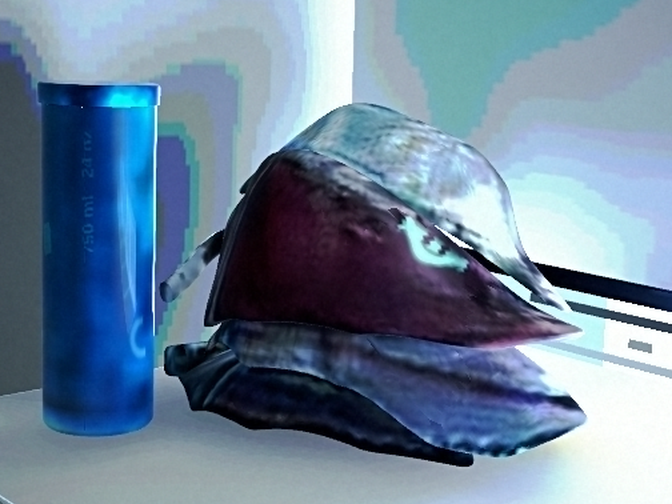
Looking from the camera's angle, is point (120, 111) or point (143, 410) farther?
point (143, 410)

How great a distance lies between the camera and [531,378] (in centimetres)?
74.9

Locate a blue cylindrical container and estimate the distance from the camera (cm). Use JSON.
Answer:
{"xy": [102, 148], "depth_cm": 72.4}

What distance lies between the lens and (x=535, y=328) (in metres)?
0.72

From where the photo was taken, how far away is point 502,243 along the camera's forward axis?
79.7cm

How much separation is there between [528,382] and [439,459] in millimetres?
76

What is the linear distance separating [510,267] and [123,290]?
24.5 cm

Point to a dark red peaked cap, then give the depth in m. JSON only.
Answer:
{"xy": [286, 244], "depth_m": 0.722}

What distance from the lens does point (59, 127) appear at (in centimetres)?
72.6

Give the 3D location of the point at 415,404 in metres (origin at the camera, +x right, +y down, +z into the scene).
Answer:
(0.047, 0.090, 0.722)

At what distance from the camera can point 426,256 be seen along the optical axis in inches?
28.45

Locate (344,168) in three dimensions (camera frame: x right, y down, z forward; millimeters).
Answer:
(5, -51, 743)

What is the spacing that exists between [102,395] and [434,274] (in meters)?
0.22

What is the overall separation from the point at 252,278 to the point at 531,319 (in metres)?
0.17

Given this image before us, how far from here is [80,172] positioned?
28.56 inches

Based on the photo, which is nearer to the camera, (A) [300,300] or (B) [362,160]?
(A) [300,300]

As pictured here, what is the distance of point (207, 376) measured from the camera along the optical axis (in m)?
0.82

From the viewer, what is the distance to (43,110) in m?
0.74
